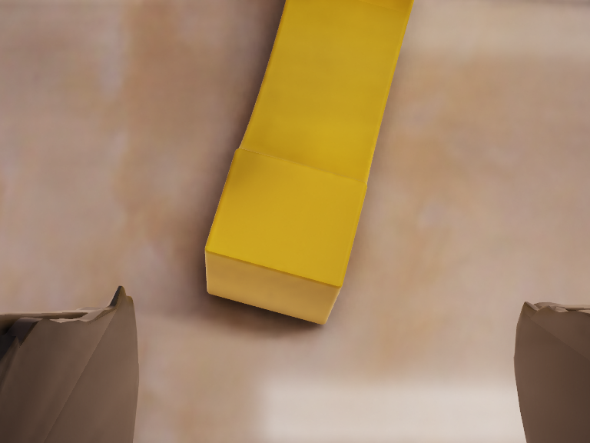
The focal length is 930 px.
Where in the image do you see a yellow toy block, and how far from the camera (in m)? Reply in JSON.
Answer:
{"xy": [290, 198], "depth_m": 0.154}

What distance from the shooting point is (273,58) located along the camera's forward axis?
173mm

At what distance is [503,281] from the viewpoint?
0.593 feet

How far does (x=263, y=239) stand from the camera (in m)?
0.152

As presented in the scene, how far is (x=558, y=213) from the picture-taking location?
186 millimetres

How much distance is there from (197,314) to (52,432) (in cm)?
9.3

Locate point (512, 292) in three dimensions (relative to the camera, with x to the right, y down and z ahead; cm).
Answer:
(4.2, 1.4, 18.0)

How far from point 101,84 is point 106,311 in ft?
0.321

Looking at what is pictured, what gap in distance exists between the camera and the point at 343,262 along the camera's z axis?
0.151m

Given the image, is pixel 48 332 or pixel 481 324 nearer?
pixel 48 332

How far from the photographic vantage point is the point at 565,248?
184 millimetres

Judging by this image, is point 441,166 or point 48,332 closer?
point 48,332

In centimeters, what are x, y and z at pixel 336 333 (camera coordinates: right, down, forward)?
(0.8, 2.1, 17.5)

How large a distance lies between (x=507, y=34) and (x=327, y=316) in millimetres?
76

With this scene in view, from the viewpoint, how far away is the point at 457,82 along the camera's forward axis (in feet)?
0.639

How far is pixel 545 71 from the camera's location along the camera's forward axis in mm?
197
